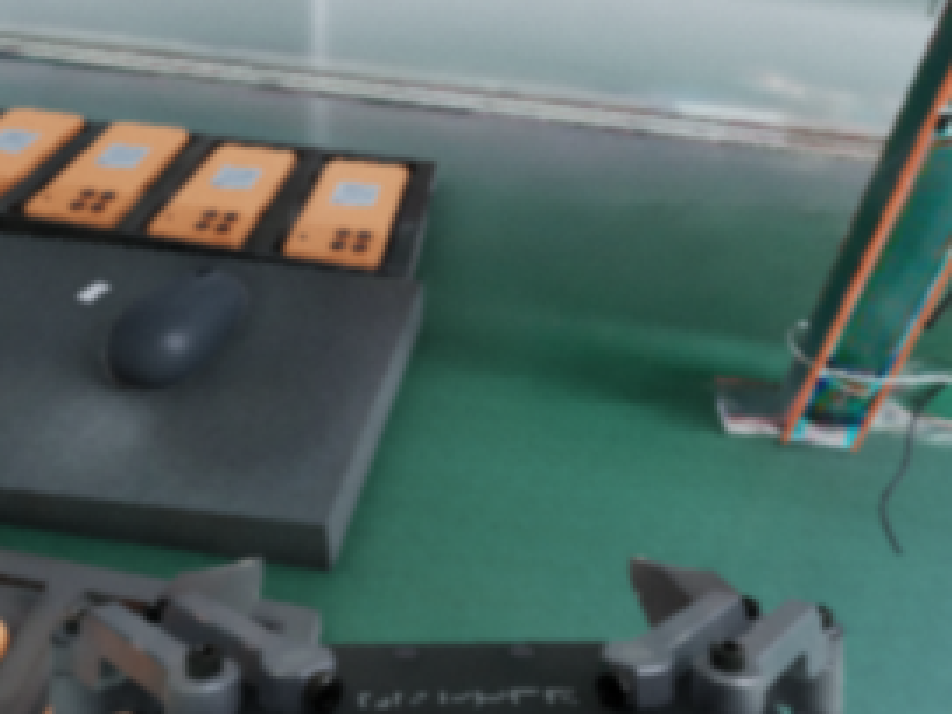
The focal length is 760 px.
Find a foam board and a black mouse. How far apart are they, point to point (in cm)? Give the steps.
Foam board: at (159, 470), depth ≈ 40.4 cm
Black mouse: at (173, 323), depth ≈ 45.0 cm
Gap in the image plane ≈ 7.8 cm
Depth gap = 45.0 - 40.4 = 4.6 cm
Total distance = sqrt(gap in the image plane^2 + depth gap^2) = sqrt(7.8^2 + 4.6^2) = 9.1 cm
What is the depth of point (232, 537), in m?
0.40
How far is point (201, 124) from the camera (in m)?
0.81
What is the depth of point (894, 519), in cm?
45.4
